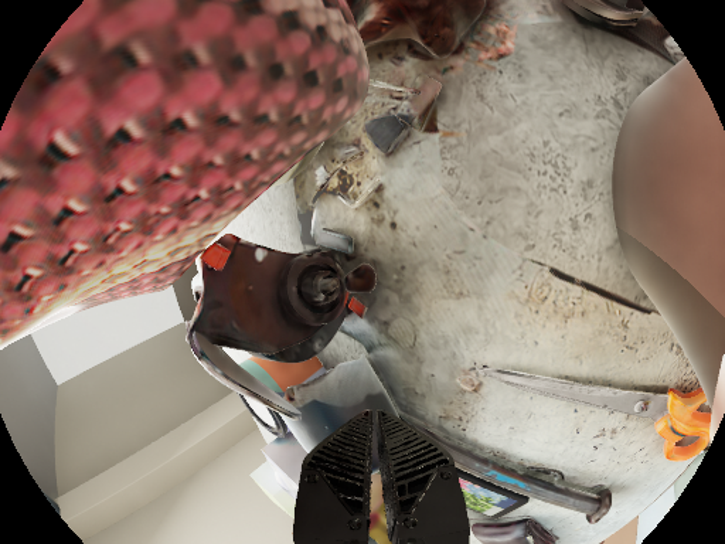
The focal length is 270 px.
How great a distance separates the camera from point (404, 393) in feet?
0.729

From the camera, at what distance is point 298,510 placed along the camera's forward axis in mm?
62

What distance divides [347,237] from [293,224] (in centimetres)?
6.6

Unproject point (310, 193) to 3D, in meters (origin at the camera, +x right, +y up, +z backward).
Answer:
(-0.042, 0.064, -0.209)

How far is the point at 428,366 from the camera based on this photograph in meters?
0.197

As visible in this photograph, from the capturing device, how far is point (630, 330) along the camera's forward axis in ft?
0.324

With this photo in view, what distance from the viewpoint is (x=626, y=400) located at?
0.099 meters

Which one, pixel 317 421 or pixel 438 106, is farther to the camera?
pixel 317 421

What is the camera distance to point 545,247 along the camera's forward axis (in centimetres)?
12.2

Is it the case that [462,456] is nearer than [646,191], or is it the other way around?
[646,191]

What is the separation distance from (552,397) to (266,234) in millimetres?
289

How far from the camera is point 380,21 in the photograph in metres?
0.108

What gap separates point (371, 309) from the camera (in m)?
0.211

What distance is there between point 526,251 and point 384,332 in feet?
0.410

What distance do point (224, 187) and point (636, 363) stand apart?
22.8cm

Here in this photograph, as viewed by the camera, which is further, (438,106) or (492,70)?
(438,106)

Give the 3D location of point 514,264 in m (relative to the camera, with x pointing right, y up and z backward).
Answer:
(0.087, 0.004, -0.136)
